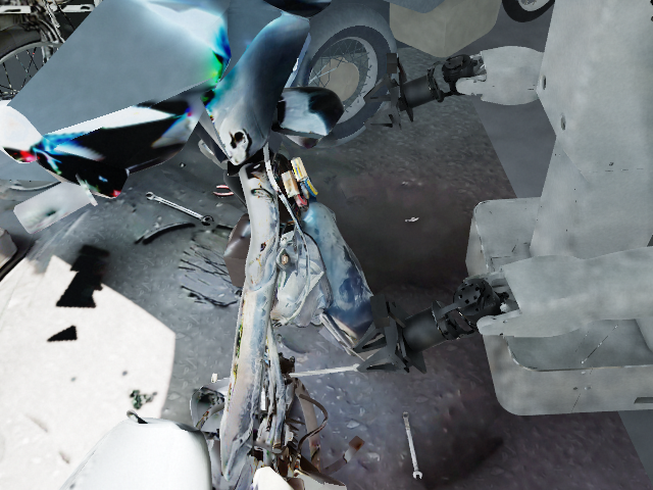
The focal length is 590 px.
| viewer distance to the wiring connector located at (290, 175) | 84.2 cm. |
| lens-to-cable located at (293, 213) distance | 85.2 cm. |
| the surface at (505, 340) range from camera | 122.1 cm. |
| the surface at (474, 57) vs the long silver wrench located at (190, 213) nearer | The surface at (474, 57). |
